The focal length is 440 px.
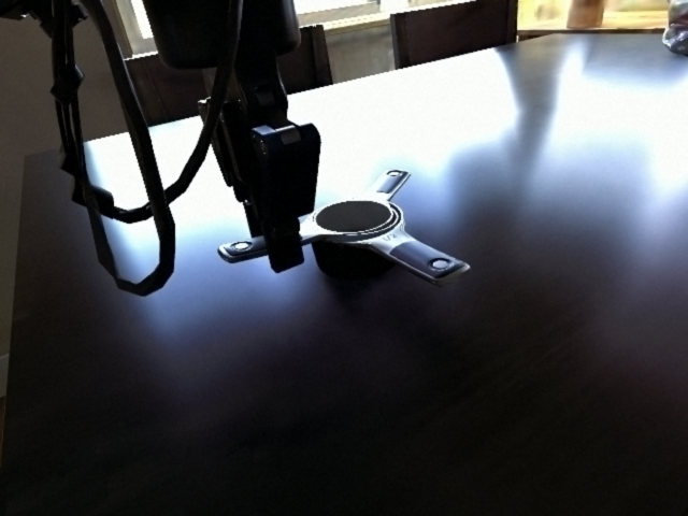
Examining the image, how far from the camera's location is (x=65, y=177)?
61.5 centimetres

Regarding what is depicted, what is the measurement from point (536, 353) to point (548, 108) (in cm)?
52.5

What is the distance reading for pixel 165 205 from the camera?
106mm

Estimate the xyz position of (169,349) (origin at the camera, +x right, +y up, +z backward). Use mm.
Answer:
(-109, -57, -273)

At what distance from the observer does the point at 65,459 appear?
212mm

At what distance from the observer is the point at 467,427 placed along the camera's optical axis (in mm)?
203

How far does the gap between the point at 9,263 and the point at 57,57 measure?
1.43 m

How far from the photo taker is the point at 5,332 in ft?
4.25

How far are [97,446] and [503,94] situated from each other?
75.8 centimetres

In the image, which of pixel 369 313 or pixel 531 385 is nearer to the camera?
pixel 531 385

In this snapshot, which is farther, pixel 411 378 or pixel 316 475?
pixel 411 378

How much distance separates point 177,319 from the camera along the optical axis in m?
0.30

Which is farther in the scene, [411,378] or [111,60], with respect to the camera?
[411,378]

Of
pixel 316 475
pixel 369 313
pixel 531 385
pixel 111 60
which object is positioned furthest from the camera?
pixel 369 313

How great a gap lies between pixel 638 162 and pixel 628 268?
0.21 metres

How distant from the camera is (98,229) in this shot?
12.7 centimetres

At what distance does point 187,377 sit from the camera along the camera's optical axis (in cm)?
25.1

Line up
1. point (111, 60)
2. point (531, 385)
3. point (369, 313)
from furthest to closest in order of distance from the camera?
point (369, 313) → point (531, 385) → point (111, 60)

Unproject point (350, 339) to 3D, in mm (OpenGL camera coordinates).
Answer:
(4, -49, -263)

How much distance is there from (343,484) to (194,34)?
0.686 feet

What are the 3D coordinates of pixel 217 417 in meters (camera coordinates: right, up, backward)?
(-0.064, -0.081, -0.224)

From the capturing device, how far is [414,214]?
1.297ft

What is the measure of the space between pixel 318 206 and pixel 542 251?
209 millimetres
